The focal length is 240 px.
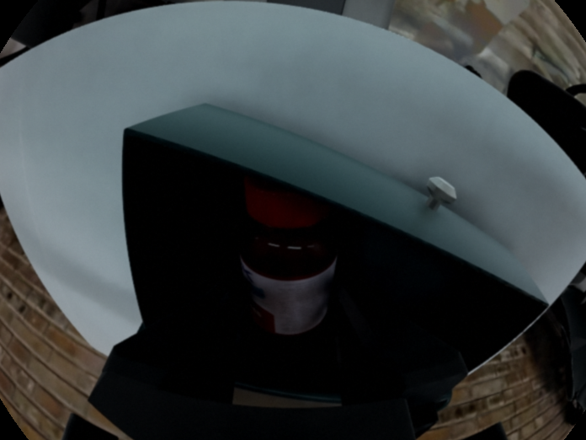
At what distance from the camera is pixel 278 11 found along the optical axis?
0.074 m

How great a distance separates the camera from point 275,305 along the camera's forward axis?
9.8 centimetres

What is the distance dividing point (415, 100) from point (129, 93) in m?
0.148

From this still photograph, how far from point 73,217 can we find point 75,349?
0.545 metres

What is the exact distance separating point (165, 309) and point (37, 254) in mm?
296

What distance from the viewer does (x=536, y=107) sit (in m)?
0.272

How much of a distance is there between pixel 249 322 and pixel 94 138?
0.563 ft

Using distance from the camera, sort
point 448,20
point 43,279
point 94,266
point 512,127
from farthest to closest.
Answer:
1. point 448,20
2. point 43,279
3. point 94,266
4. point 512,127

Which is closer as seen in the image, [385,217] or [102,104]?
[385,217]

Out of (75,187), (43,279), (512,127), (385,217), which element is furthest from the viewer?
(43,279)

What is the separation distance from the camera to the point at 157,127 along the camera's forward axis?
57mm

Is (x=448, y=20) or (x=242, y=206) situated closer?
(x=242, y=206)

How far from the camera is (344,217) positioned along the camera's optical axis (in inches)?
4.84

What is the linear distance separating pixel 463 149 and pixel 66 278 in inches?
17.06

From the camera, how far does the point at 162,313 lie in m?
0.129

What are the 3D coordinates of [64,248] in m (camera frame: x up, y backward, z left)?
(-0.029, -0.174, 0.255)

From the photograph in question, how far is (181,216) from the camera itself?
0.121m

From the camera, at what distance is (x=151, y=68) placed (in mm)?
89

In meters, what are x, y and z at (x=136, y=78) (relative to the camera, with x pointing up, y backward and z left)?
(0.076, -0.091, 0.083)

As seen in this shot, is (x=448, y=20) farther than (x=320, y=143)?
Yes

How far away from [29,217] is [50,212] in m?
0.081

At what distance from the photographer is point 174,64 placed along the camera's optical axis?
8.8 centimetres

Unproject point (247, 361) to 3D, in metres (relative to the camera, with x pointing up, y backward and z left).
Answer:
(-0.096, -0.139, 0.031)
